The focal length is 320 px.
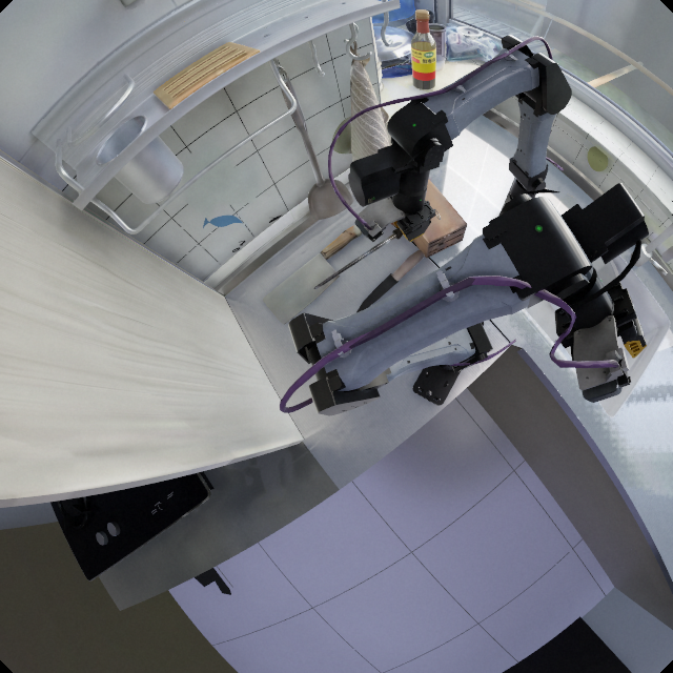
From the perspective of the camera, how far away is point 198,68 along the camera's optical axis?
0.925 feet

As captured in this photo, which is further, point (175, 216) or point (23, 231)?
point (175, 216)

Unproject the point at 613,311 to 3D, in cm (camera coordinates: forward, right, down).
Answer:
(25.5, 29.8, -2.7)

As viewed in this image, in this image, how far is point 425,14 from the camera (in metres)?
0.423

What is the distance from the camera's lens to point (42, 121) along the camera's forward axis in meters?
0.215

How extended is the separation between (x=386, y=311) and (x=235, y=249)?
1.761 ft

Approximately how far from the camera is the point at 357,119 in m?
0.511

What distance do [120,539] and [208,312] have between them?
67.0 centimetres

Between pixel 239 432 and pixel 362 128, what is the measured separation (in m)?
0.576

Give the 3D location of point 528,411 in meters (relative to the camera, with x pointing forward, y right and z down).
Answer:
(0.853, 0.593, 0.232)

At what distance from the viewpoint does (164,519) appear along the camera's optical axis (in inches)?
23.34

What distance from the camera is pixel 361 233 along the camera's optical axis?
73.9 cm

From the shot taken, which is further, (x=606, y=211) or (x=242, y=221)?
(x=242, y=221)

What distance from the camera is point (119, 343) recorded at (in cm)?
30.7

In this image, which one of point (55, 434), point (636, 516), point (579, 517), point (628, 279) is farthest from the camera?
point (579, 517)

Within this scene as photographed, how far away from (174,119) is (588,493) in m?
1.342

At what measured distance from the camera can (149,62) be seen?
0.260 meters
